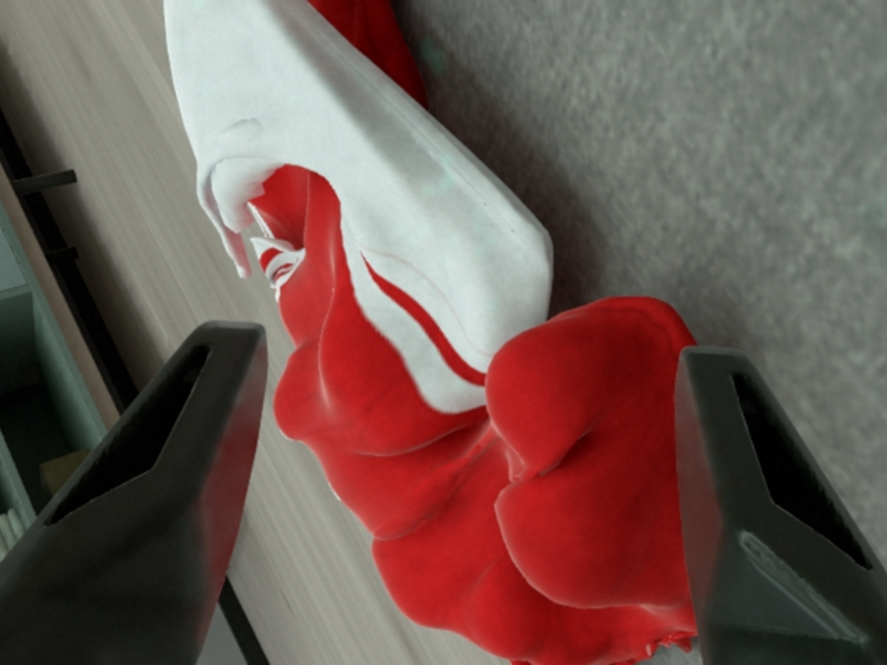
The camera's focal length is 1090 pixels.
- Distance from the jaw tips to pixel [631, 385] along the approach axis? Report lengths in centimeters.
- 5.5 cm
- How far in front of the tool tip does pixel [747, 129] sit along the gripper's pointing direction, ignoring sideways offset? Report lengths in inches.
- 2.9 in
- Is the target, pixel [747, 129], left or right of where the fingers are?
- right
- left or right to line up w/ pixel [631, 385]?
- right
